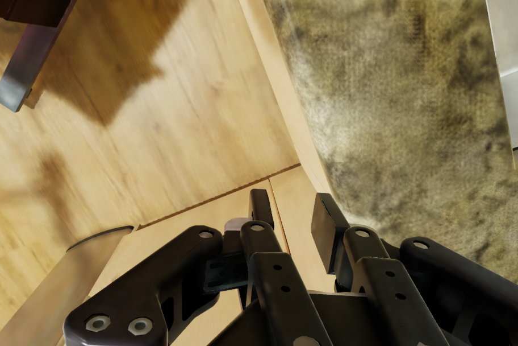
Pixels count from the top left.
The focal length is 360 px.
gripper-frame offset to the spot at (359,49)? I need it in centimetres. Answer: right by 3.5 / up by 7.2 / forward by 3.2
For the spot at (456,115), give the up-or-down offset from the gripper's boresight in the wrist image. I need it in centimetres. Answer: up by 4.0
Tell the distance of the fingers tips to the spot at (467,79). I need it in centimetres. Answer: 11.3
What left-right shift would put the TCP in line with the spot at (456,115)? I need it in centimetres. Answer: right by 9.0
